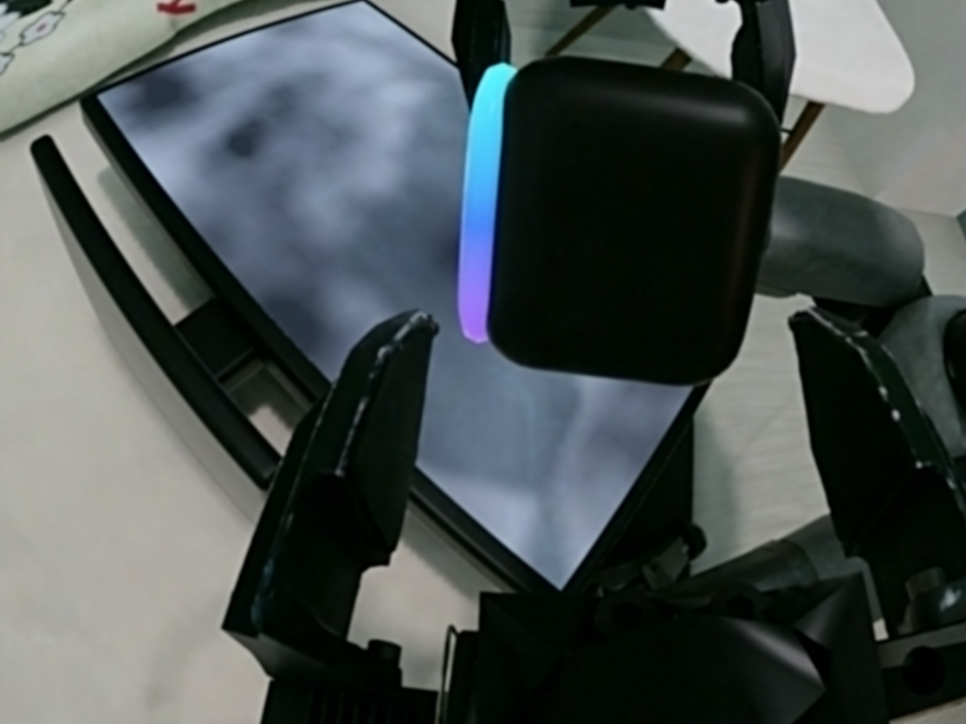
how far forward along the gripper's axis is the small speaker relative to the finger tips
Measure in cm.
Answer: Approximately 1.2 centimeters.
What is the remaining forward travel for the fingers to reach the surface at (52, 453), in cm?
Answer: Approximately 2.5 centimeters.
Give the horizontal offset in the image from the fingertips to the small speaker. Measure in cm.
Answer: Left: 1.0 centimeters.
